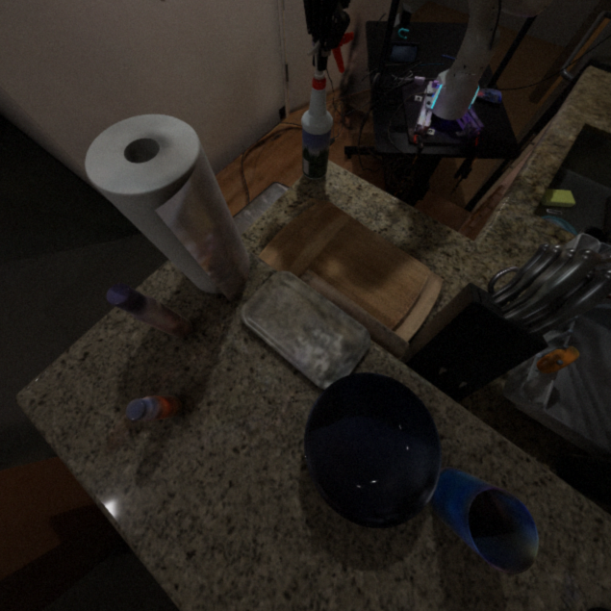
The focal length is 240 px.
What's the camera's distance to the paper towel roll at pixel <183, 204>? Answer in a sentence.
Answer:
Looking through the camera, the paper towel roll at pixel <183, 204> is about 0.288 meters away.
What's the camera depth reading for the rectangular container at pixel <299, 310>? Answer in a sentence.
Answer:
The camera sees the rectangular container at pixel <299, 310> at a depth of 0.515 meters.
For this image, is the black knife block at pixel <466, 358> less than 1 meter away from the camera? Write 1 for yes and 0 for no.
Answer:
1
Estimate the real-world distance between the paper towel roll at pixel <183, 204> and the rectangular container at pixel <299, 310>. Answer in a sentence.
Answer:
The distance separating the paper towel roll at pixel <183, 204> and the rectangular container at pixel <299, 310> is roughly 0.293 meters.
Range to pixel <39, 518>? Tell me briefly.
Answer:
The picture puts pixel <39, 518> at a depth of 0.671 meters.
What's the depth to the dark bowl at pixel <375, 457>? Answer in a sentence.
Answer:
The range from the camera to the dark bowl at pixel <375, 457> is 0.420 meters.
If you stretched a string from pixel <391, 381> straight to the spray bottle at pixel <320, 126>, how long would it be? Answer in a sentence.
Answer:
Between pixel <391, 381> and the spray bottle at pixel <320, 126>, the distance is 0.643 meters.
